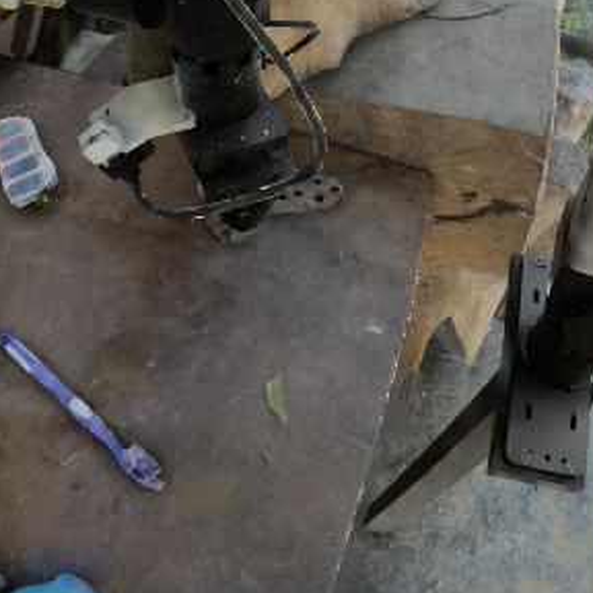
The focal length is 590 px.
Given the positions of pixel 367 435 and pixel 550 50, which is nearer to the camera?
pixel 367 435

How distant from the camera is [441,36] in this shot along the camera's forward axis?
0.538m

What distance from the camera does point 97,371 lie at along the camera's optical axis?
0.427 metres

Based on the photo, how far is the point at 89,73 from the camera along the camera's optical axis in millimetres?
933

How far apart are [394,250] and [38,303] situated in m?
0.306

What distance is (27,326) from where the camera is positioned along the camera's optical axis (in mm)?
439

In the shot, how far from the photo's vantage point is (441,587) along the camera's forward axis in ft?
3.224

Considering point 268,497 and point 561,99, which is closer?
point 268,497

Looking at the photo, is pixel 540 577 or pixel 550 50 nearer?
pixel 550 50

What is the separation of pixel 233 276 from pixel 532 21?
40.3 cm

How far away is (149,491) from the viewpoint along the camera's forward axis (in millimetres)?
385

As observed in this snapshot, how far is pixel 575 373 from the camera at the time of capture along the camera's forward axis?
1.360 feet

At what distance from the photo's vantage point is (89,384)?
0.421m

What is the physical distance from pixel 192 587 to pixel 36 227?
32.8 cm

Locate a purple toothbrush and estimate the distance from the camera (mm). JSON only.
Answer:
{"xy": [132, 458], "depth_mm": 382}

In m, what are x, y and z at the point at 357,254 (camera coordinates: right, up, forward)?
(0.052, 0.036, 0.510)

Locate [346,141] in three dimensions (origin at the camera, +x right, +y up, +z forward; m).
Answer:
(0.050, 0.152, 0.567)

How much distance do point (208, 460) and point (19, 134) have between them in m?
0.367
